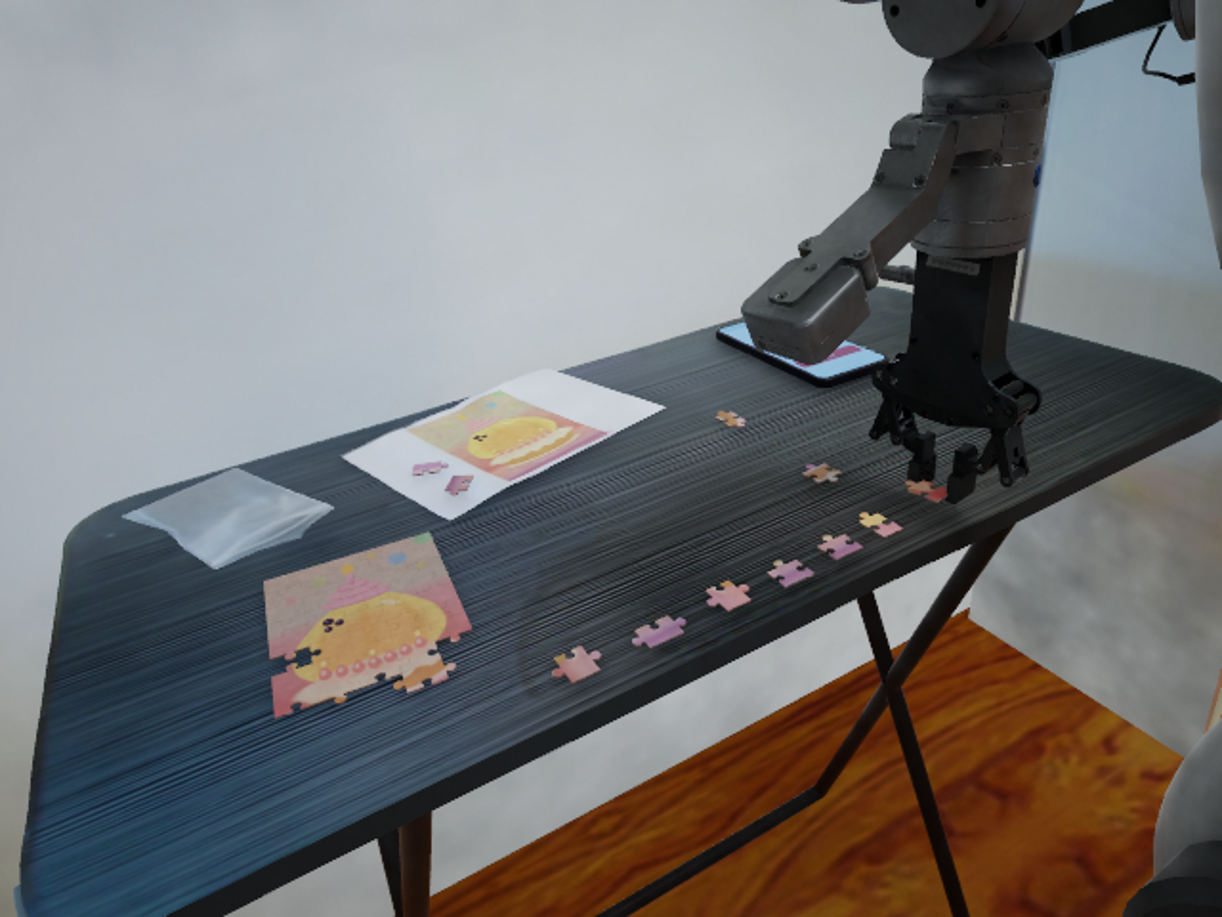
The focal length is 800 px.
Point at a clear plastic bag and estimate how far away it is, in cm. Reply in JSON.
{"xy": [207, 522], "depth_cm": 54.6}
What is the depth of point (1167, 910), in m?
0.237
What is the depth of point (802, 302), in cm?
34.3
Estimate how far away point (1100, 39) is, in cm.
55.8
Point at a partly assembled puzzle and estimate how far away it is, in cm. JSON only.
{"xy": [401, 579], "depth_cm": 47.3}
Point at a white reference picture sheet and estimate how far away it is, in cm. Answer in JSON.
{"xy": [533, 425], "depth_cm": 64.4}
